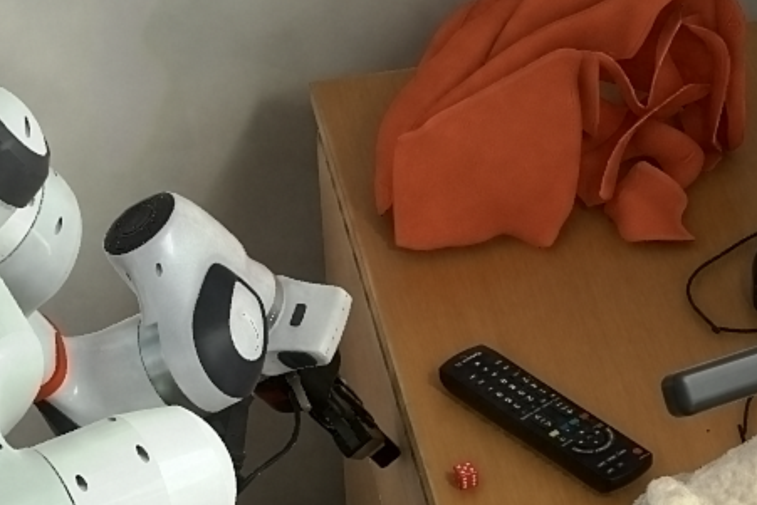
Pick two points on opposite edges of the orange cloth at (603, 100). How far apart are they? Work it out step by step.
Real span: about 30.9 cm
Opposite edges: (389, 107), (744, 97)
Span in pixels = sqrt((744 - 389)^2 + (107 - 97)^2) = 355 px
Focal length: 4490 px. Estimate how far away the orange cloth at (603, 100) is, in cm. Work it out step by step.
Distance from the camera = focal length * real span / span in pixels = 4490 * 30.9 / 355 = 390.8 cm
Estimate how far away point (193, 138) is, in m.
4.193
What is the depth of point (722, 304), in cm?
374.9
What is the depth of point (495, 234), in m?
3.837
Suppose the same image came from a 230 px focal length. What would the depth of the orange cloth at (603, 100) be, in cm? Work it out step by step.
Distance from the camera = focal length * real span / span in pixels = 230 * 30.9 / 355 = 20.0 cm
